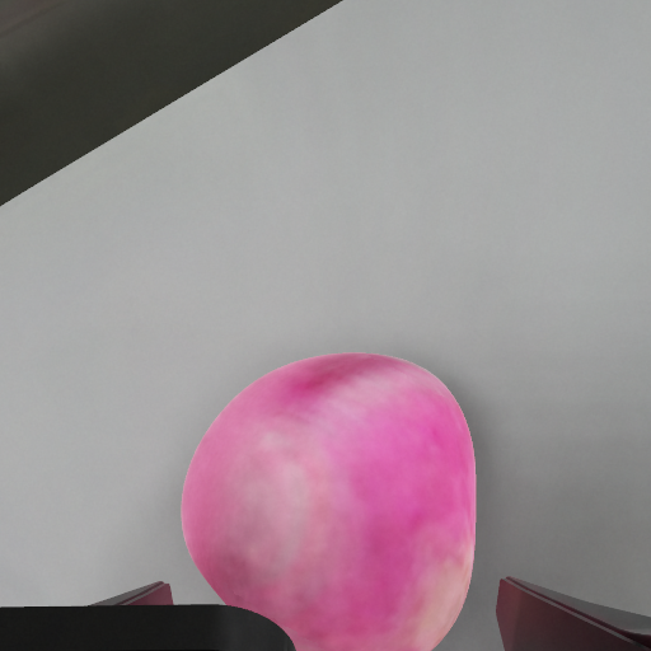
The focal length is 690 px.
more distant: point 214,244 or point 275,426:
Point 214,244.
the pink peach located at 366,477 depth value:
141 mm.
point 266,575 z-depth:
137 mm.
